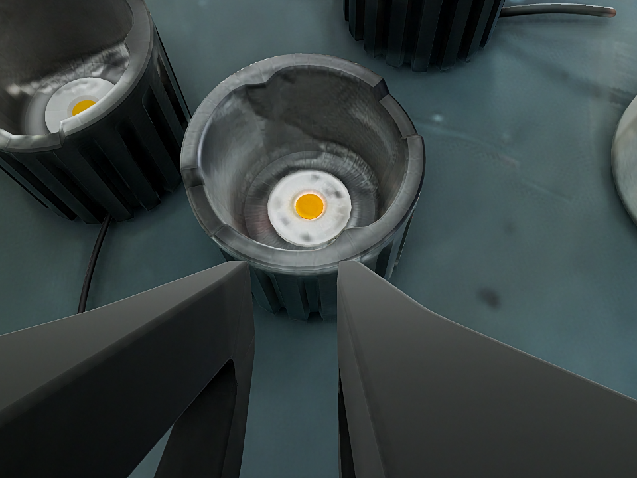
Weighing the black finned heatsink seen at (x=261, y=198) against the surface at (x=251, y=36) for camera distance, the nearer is the black finned heatsink seen at (x=261, y=198).
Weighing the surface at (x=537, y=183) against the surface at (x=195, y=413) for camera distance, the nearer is the surface at (x=195, y=413).
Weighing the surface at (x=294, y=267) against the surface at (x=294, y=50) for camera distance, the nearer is the surface at (x=294, y=267).
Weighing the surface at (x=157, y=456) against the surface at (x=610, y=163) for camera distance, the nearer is the surface at (x=157, y=456).
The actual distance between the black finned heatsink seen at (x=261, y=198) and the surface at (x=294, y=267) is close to 0.049 metres.
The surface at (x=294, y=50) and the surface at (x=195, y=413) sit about 0.183 metres from each other.
